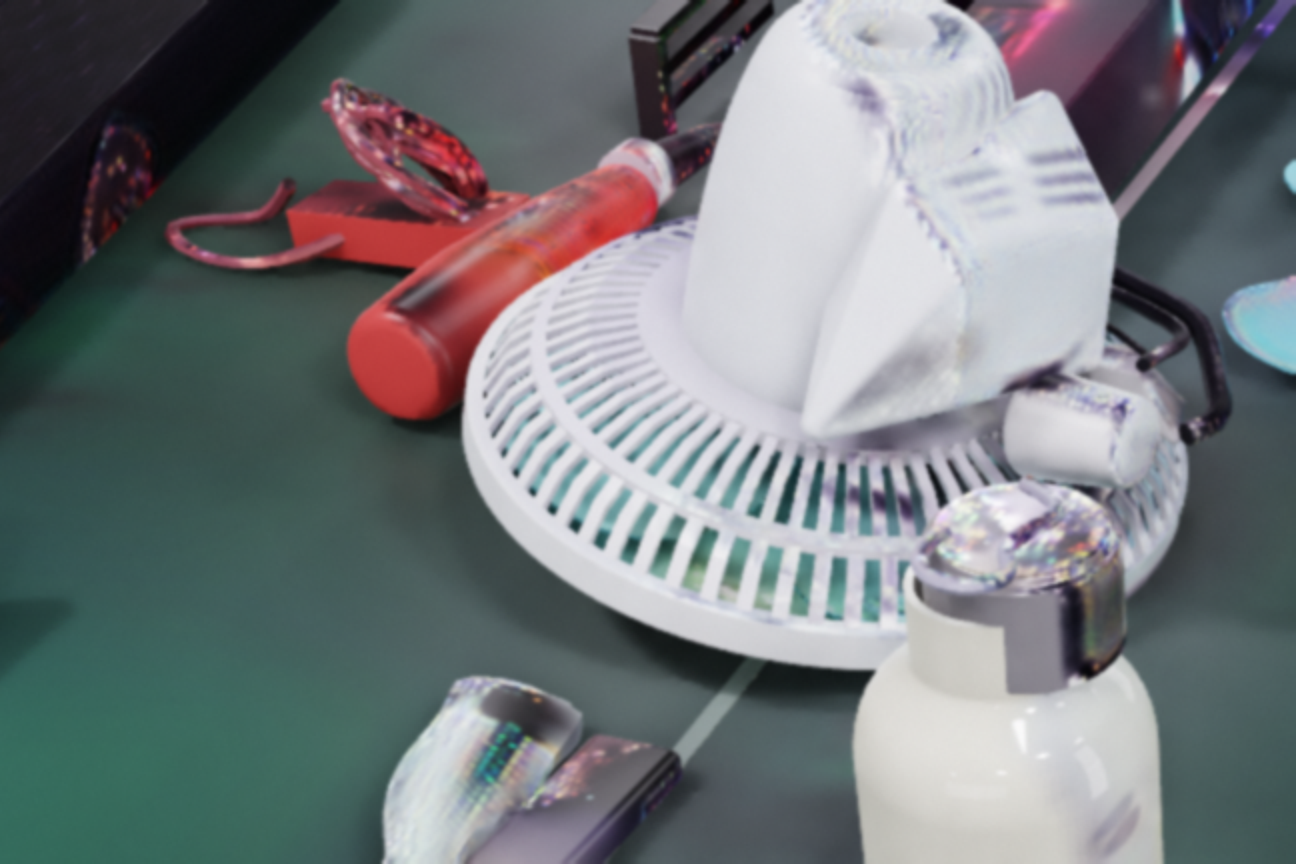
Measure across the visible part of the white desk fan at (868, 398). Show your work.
Actual size ≈ 17.7 cm
Opposite edges: (654, 627), (1089, 163)
Size in the image = √((1089 - 654)² + (627 - 163)²) = 636 px
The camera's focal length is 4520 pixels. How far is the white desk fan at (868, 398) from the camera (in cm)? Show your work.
Depth = focal length · actual size / size in the image = 4520 · 17.7 / 636 = 125.8 cm
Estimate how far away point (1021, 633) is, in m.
1.066
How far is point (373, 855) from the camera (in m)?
1.227
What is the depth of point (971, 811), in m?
1.076
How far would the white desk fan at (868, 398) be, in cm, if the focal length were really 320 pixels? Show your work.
Depth = focal length · actual size / size in the image = 320 · 17.7 / 636 = 8.9 cm
